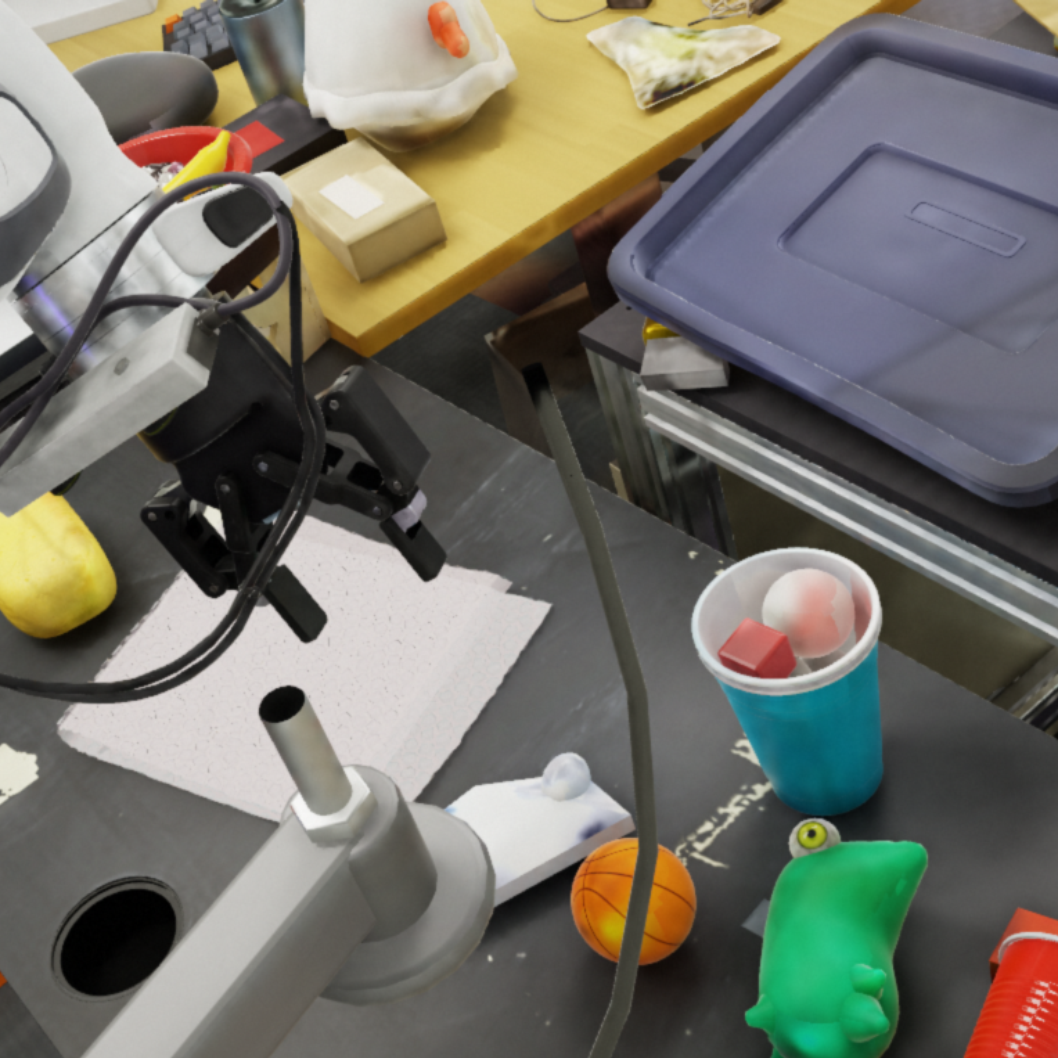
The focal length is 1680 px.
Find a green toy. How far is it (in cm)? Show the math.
Pixel: (834, 994)
Opposite edges: (764, 934), (891, 962)
Size in pixels = √((891 − 764)² + (962 − 934)²) = 130 px
True size ≈ 5.9 cm
Depth = focal length × true size ÷ size in pixels = 1680 × 5.9 ÷ 130 = 76.2 cm
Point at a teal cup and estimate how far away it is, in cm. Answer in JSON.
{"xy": [824, 769], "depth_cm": 86.5}
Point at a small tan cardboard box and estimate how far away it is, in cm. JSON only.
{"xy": [398, 220], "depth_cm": 136.9}
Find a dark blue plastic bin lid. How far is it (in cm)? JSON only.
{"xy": [958, 244], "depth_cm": 100.0}
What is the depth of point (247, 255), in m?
1.286
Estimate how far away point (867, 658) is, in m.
0.824
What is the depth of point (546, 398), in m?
0.310
